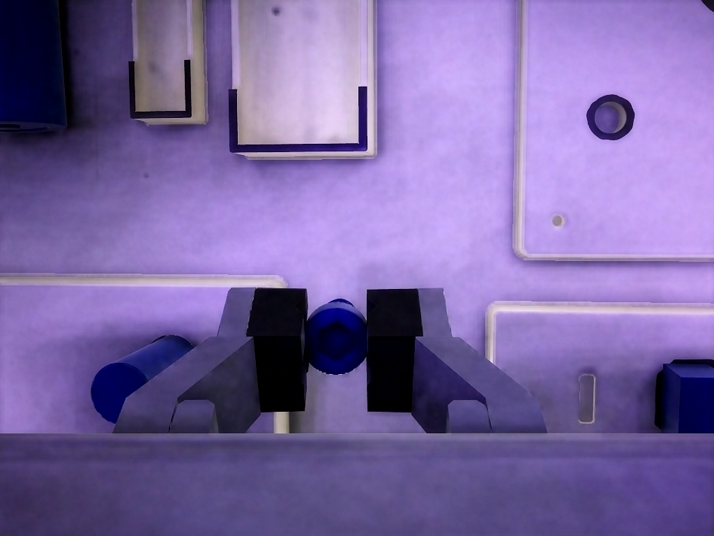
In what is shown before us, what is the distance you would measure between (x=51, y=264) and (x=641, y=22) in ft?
0.630

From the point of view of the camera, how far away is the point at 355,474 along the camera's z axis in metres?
0.089

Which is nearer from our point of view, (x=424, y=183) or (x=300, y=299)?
(x=300, y=299)

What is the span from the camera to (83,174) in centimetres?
23.6

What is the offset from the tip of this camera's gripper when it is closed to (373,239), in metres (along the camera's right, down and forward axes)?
(0.009, -0.017, 0.080)

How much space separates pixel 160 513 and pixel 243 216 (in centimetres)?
15.4

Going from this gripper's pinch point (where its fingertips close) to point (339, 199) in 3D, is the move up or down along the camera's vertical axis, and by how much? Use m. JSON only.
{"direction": "up", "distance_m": 0.030}

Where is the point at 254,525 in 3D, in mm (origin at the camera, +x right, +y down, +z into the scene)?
(-12, 29, 83)

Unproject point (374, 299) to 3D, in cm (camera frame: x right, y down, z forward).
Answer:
(0.3, 0.6, 13.6)

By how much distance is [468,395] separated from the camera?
0.381 feet

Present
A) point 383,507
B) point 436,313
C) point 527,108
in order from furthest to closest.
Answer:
point 527,108 → point 436,313 → point 383,507

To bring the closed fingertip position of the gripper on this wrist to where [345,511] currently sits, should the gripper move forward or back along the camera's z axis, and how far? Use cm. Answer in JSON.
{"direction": "back", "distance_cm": 6.3}

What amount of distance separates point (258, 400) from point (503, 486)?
58mm

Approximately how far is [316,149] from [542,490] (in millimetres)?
137

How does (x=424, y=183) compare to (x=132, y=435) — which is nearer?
(x=132, y=435)

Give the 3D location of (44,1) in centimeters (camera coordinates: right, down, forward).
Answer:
(-8.9, -7.6, 21.2)

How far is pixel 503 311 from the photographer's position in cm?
21.6

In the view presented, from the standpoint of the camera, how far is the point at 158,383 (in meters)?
0.115

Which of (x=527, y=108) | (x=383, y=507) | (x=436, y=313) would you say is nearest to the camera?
(x=383, y=507)

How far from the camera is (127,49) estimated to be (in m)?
0.231

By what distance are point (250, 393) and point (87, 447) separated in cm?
4.0

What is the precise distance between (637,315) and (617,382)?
2.0 cm

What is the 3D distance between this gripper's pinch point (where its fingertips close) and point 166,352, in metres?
0.079

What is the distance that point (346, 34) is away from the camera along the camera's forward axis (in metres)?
0.217

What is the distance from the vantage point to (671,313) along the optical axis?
211mm

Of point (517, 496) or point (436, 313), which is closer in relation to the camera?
point (517, 496)

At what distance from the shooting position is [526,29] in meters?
0.208
